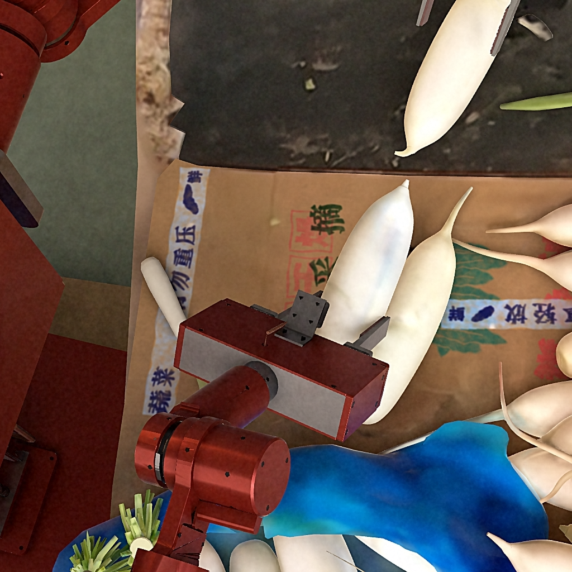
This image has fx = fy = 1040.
Using depth, how far is the slender pale rod at 168,308 from the long green bean at 559,103 in millimetres? Leave out the unit.
509
How far is the spot at 12,318 from the white radish at 560,270 in millimetres? Leave out the unit.
560
Need depth of the white radish at 560,270 from the camera. Use millimetres. Leave out the unit.
1088
Is the slender pale rod at 168,308 less than 500 mm out from the lens? Yes or no?
no
Out of the long green bean at 559,103 and the spot at 33,317, which one is the farther away?
long green bean at 559,103
depth of the spot at 12,318
Use millimetres. Leave out the unit.
897
Is the spot at 50,411 farther from the camera than the spot at 473,539, or is it the other way around?
spot at 50,411
From the camera's point of view, is the spot at 458,199 more than 2000 mm away? Yes or no?
no
